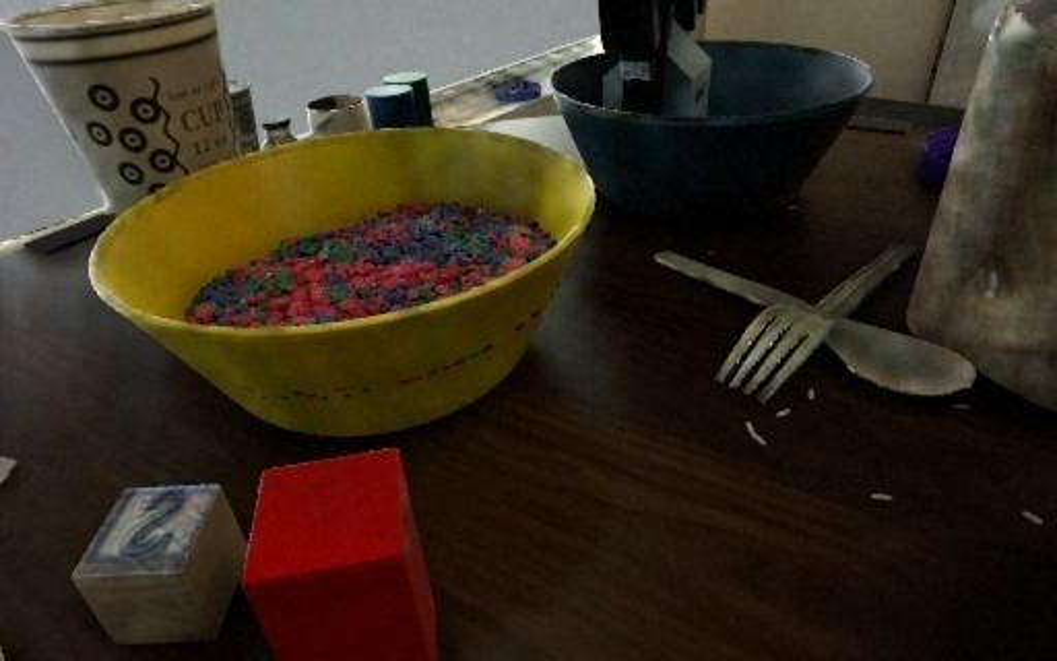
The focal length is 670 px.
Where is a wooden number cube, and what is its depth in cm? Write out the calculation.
Position in the image: (168, 579)
Edges: (155, 487), (163, 642)
Size in pixels = sqrt((163 - 155)^2 + (642 - 487)^2) = 155 px
True size ≈ 3.9 cm
Depth = focal length * true size / size in pixels = 670 * 3.9 / 155 = 16.9 cm
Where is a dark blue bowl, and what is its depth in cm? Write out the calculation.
Position in the image: (702, 174)
Edges: (568, 130), (844, 130)
Size in pixels = 844 - 568 = 276 px
True size ≈ 13.8 cm
Depth = focal length * true size / size in pixels = 670 * 13.8 / 276 = 33.5 cm
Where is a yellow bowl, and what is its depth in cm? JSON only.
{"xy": [149, 253], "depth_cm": 25.2}
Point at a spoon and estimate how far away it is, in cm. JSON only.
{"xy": [921, 360], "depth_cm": 24.7}
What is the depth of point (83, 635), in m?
0.179
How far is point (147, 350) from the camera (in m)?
0.293
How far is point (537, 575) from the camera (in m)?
0.186
